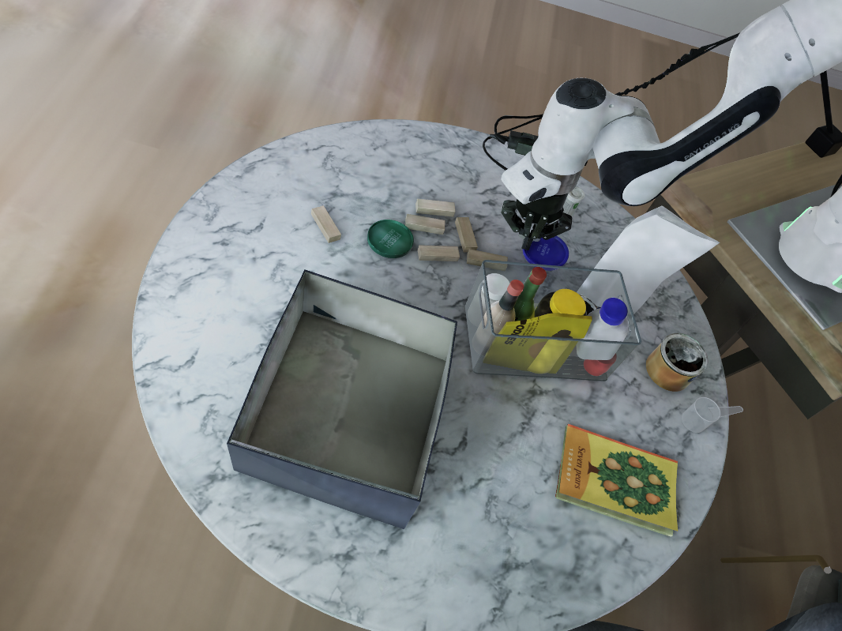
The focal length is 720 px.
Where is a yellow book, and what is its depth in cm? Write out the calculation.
Location: (652, 500)
Opposite edges: (560, 460), (676, 499)
Apparent size = sqrt((676 - 560)^2 + (499 - 460)^2) = 122 px
Physical size ≈ 19.3 cm
Depth = focal length * physical size / apparent size = 720 * 19.3 / 122 = 113.9 cm
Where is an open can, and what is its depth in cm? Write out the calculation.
Location: (677, 379)
Opposite edges: (655, 383), (697, 341)
Apparent size = sqrt((697 - 655)^2 + (383 - 341)^2) = 59 px
Physical size ≈ 10.6 cm
Depth = focal length * physical size / apparent size = 720 * 10.6 / 59 = 129.4 cm
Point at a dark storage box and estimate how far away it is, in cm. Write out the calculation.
Location: (339, 417)
Opposite edges: (314, 499), (384, 296)
Apparent size = sqrt((384 - 314)^2 + (499 - 296)^2) = 215 px
Physical size ≈ 33.1 cm
Depth = focal length * physical size / apparent size = 720 * 33.1 / 215 = 110.8 cm
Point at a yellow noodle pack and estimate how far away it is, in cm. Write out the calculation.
Location: (547, 328)
Opposite edges: (506, 322), (589, 327)
Apparent size = sqrt((589 - 506)^2 + (327 - 322)^2) = 83 px
Physical size ≈ 13.0 cm
Depth = focal length * physical size / apparent size = 720 * 13.0 / 83 = 112.8 cm
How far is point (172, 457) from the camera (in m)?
1.037
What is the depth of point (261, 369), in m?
1.024
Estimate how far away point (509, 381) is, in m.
1.220
